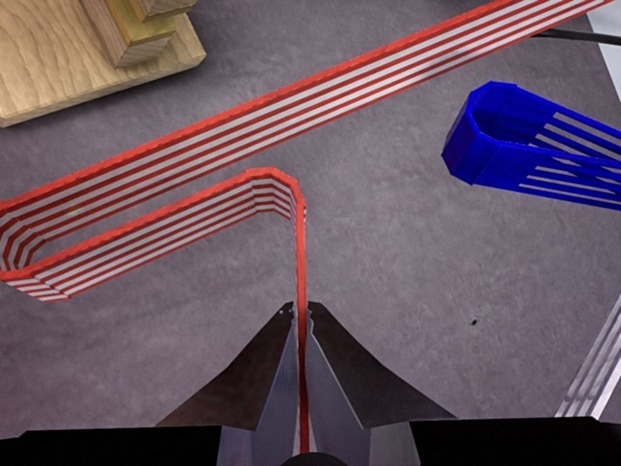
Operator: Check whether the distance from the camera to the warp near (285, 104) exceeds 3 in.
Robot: yes
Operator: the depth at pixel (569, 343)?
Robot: 16.8 in
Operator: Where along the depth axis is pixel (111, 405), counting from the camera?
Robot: 9.8 in
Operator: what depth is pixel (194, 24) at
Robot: 11.8 in
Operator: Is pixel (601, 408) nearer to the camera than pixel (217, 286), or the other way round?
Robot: pixel (601, 408)
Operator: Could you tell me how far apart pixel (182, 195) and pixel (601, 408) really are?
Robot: 8.2 in
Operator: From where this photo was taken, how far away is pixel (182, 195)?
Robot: 11.1 in
